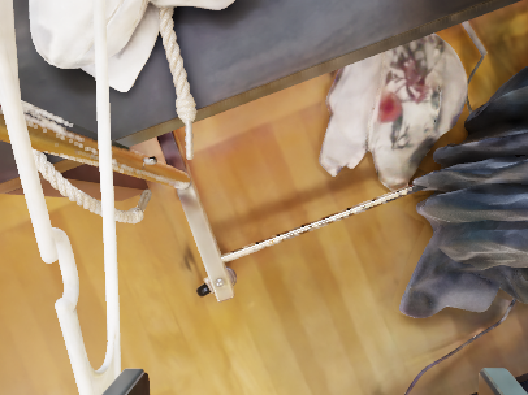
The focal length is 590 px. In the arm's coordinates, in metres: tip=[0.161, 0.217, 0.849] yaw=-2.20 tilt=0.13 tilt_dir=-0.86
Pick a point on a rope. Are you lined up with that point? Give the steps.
Rope: pixel (86, 202)
Where the gripper would land: (293, 240)
Offset right in the image ≈ -0.190 m
Offset up in the image ≈ 0.057 m
Image right, in the arm's axes = (cos(yaw), sin(yaw)) = (cos(-2.20), sin(-2.20)) = (-0.589, -0.808)
Image up, in the arm's axes = (-sin(yaw), cos(yaw)) = (0.808, -0.589)
Move = offset right × image right + offset up × image up = -0.190 × (-0.589, -0.808) + 0.057 × (0.808, -0.589) = (0.158, 0.120) m
Goal = tip + move = (0.161, 0.217) + (0.158, 0.120) = (0.319, 0.337) m
Length of the move = √(0.158² + 0.120²) = 0.198 m
Lined up (within 0.02 m)? 0.198 ≥ 0.02, so no
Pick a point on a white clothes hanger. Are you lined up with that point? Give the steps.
White clothes hanger: pixel (91, 383)
Where the gripper would land: (293, 240)
Offset right in the image ≈ -0.105 m
Offset up in the image ≈ -0.037 m
Image right, in the arm's axes = (cos(yaw), sin(yaw)) = (cos(-2.20), sin(-2.20)) = (-0.589, -0.808)
Image up, in the arm's axes = (-sin(yaw), cos(yaw)) = (0.808, -0.589)
Move = offset right × image right + offset up × image up = -0.105 × (-0.589, -0.808) + (-0.037) × (0.808, -0.589) = (0.032, 0.107) m
Goal = tip + move = (0.161, 0.217) + (0.032, 0.107) = (0.193, 0.324) m
Length of the move = √(0.032² + 0.107²) = 0.112 m
Lined up (within 0.02 m)? 0.112 ≥ 0.02, so no
